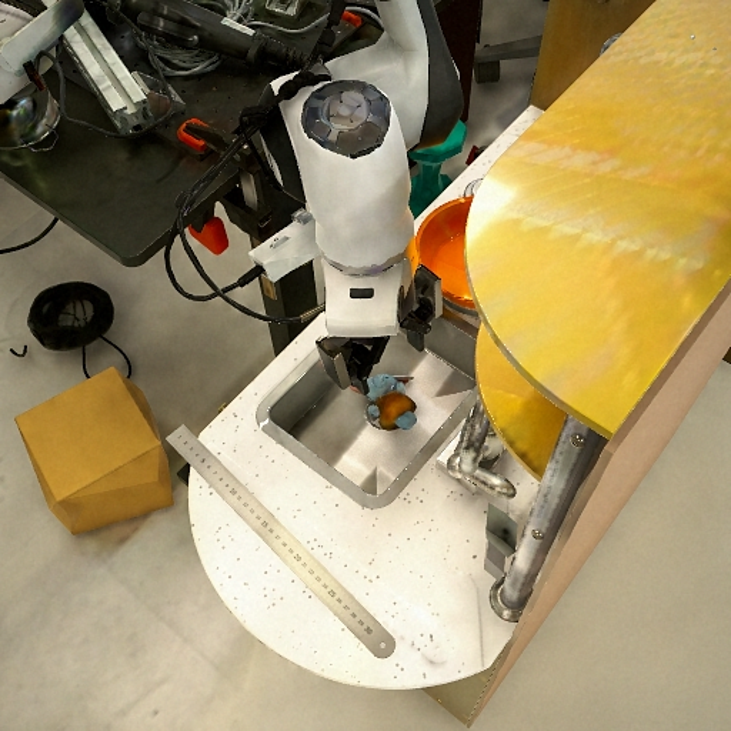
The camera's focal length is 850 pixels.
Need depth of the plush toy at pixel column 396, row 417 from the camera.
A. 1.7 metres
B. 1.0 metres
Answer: B
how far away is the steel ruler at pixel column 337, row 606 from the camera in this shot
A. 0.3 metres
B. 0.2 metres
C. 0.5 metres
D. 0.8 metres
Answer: D
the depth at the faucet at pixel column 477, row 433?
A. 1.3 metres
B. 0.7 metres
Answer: B
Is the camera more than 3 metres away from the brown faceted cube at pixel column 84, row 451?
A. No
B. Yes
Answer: A
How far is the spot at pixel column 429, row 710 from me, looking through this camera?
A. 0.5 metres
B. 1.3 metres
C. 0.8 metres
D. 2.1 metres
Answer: B
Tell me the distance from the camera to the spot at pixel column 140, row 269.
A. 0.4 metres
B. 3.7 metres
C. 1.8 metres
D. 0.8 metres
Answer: C
